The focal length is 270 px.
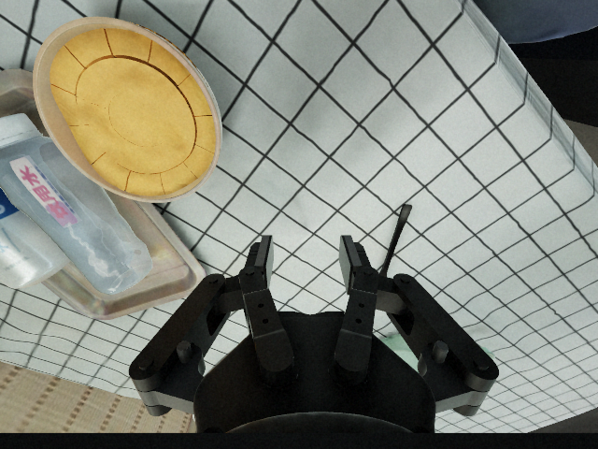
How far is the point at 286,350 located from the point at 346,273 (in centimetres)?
7.9

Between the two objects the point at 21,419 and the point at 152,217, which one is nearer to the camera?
the point at 152,217

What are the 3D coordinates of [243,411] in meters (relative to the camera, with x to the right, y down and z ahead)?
(-0.018, 0.060, 0.086)

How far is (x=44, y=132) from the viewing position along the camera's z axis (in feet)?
0.757

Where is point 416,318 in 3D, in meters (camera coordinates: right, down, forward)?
(0.054, 0.043, 0.124)

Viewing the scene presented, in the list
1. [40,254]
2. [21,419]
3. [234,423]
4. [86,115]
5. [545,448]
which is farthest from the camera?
[21,419]

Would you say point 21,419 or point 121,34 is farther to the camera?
point 21,419

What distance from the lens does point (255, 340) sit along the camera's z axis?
100 mm

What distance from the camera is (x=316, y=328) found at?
0.114m

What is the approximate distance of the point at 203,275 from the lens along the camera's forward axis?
310 mm

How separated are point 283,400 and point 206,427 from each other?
0.081ft

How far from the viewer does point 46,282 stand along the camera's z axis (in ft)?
1.019

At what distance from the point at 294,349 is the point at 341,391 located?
0.023 m

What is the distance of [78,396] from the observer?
52.6cm

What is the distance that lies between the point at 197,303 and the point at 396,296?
3.89 inches

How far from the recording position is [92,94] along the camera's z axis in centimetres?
17.5

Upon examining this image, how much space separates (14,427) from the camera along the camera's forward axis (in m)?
0.436
